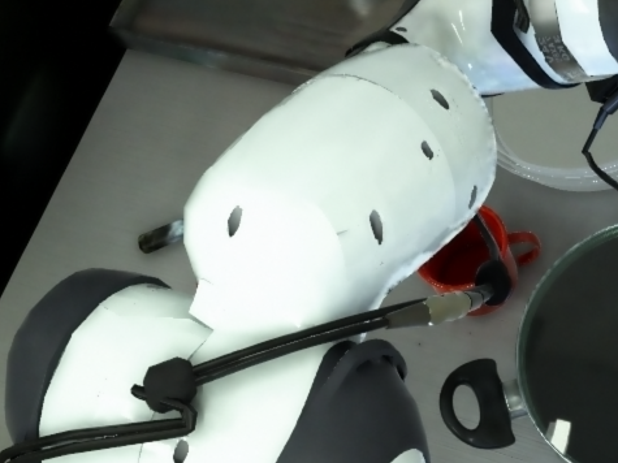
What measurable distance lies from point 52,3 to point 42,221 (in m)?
0.250

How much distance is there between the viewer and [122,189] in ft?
5.266

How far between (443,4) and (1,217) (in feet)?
2.837

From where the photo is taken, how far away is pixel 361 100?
2.316ft

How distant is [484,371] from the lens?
1269mm

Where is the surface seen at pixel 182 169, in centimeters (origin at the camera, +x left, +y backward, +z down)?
(13.5, -159.2, -6.6)

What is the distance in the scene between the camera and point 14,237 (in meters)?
1.709

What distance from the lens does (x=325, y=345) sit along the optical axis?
26.29 inches

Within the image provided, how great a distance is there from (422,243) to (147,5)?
3.462ft

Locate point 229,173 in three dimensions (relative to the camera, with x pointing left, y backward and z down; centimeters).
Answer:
(3.6, -67.5, -2.6)

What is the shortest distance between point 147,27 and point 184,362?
3.550 feet

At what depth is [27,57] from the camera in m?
1.652

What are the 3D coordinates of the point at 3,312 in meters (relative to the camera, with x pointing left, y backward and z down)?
(0.323, -1.583, 0.086)

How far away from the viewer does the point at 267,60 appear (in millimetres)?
1614

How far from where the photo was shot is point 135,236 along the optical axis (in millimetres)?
1573

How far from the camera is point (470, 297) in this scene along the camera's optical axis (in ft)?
2.389
